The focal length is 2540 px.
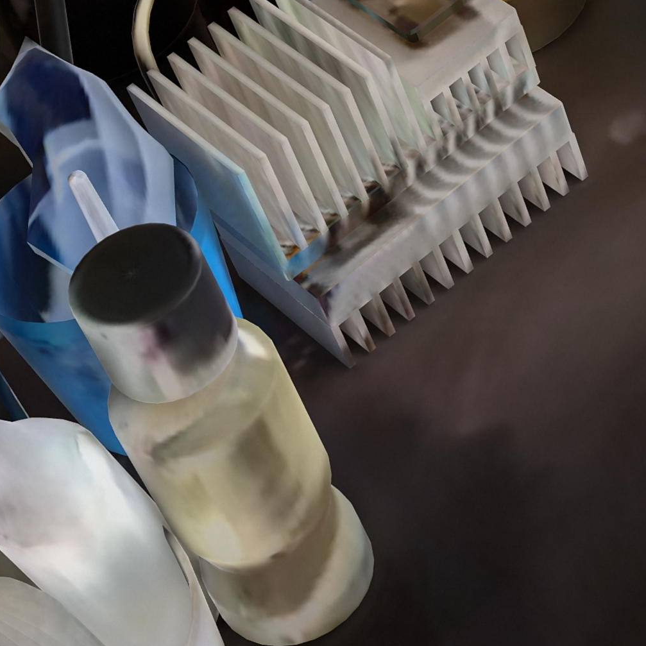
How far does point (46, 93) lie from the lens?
63.4 cm

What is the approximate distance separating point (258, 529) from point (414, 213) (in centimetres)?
11.6

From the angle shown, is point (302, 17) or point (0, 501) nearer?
point (0, 501)

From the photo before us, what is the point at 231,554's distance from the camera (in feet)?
1.95

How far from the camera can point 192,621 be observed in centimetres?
58.9

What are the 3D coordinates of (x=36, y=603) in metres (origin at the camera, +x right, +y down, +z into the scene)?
(-0.064, 0.062, 0.565)

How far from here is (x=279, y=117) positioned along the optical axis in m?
0.65

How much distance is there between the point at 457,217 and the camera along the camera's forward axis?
672mm

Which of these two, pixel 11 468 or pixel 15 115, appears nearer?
pixel 11 468

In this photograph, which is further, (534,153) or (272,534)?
(534,153)

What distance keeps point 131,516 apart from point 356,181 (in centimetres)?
11.7

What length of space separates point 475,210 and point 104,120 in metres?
0.11

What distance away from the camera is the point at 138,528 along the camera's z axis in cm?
59.9

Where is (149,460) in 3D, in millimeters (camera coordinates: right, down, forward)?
(-39, 31, 570)

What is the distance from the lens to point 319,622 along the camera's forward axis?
61.6cm

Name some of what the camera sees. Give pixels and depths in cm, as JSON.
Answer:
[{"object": "white rounded stick", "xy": [92, 208], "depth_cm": 58.0}, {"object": "heat sinks", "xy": [362, 153], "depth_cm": 66.0}, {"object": "pale yellow liquid bottle", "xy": [245, 462], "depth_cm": 57.0}]

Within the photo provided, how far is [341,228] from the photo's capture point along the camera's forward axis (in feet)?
2.18
